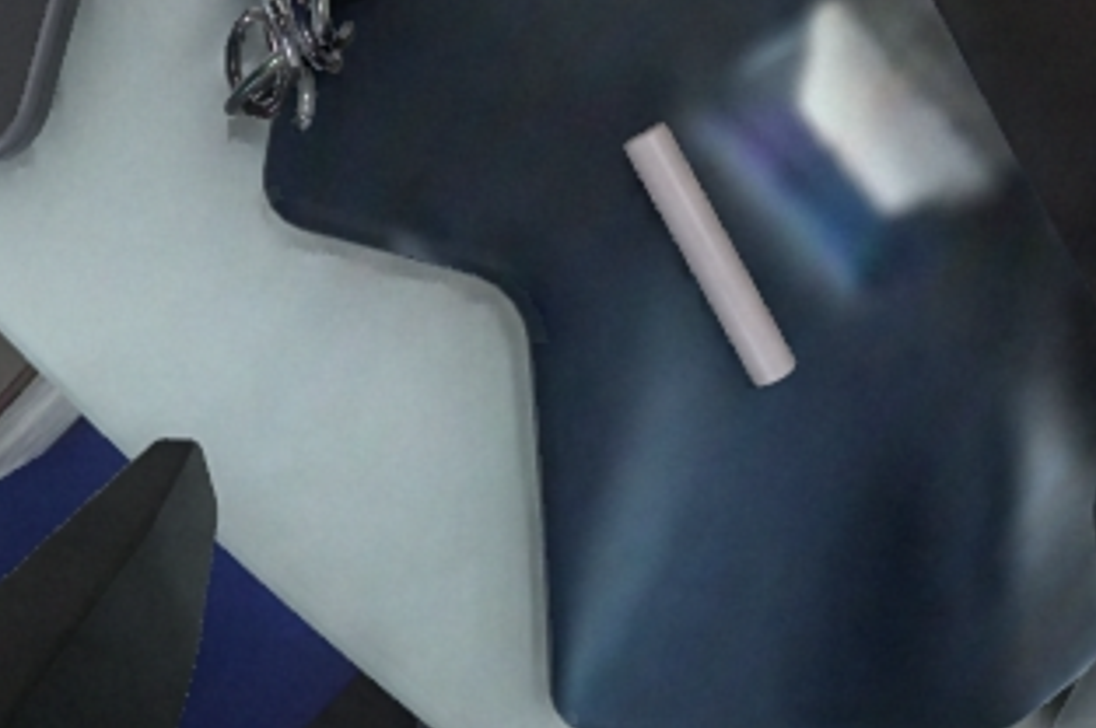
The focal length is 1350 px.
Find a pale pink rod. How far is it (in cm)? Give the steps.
Location: (740, 292)
Edges: (643, 133), (778, 377)
Size in the image = √((778 - 643)² + (377 - 133)²) = 279 px
Real size ≈ 3.2 cm
Depth = focal length · real size / size in the image = 1350 · 3.2 / 279 = 15.5 cm
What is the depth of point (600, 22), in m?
0.157
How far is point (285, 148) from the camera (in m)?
0.153
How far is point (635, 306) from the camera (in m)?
0.159
